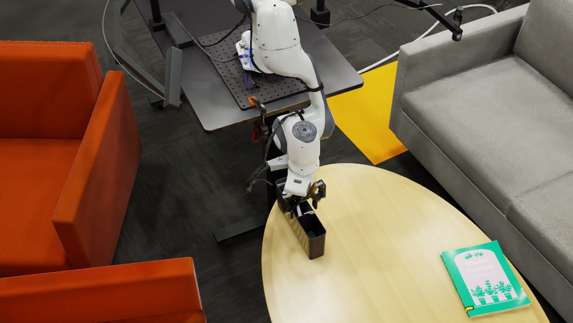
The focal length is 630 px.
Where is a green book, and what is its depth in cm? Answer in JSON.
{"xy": [480, 272], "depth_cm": 188.2}
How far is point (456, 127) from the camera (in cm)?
253.4
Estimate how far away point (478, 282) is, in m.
1.86
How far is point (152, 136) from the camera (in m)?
3.13
